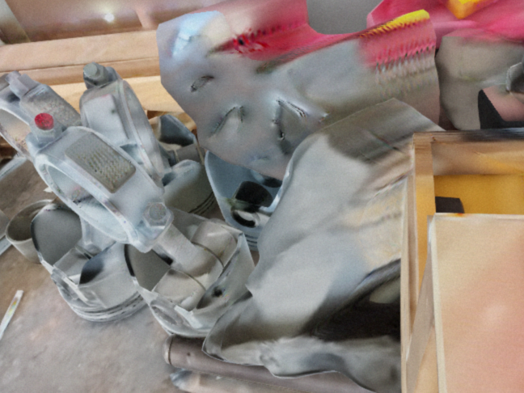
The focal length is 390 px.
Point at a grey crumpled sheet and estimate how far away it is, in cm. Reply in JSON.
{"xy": [354, 182], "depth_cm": 24.8}
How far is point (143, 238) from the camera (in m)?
0.22
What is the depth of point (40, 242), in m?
0.36
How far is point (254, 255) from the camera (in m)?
0.39
